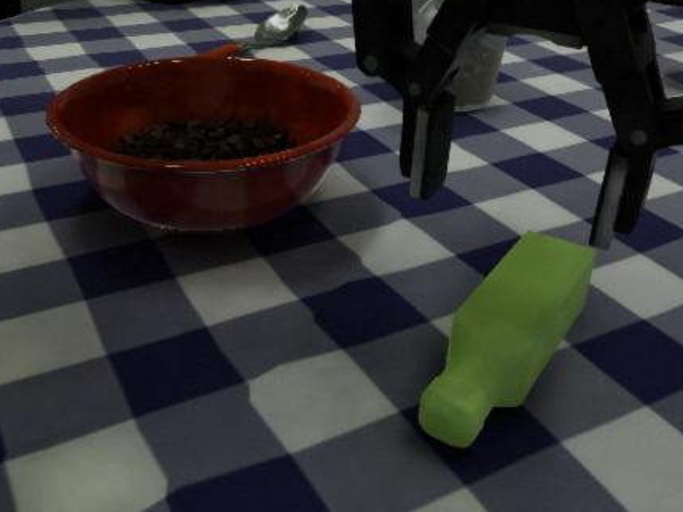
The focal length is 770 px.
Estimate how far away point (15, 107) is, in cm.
54.5
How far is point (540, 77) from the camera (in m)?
0.644
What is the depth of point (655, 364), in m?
0.315
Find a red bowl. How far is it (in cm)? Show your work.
Pixel: (288, 182)
Endpoints: (63, 144), (340, 144)
Size in pixels = 340 - 63 = 277 px
True size ~ 12.9 cm
Depth = focal length * true size / size in pixels = 770 * 12.9 / 277 = 35.9 cm
